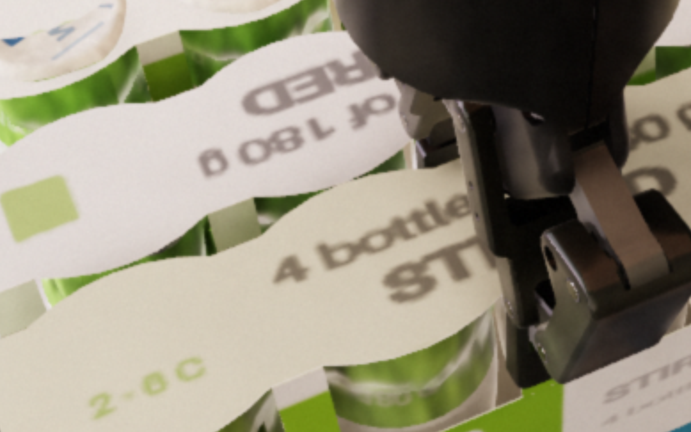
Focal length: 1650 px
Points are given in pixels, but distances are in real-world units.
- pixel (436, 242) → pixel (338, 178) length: 1.9 inches
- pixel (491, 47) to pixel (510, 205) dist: 3.1 inches
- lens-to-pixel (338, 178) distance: 18.2 inches
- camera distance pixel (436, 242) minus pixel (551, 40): 4.4 inches
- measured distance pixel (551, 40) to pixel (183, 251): 6.9 inches
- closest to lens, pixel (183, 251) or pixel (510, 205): pixel (510, 205)
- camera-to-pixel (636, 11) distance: 12.5 inches
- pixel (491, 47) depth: 12.3 inches
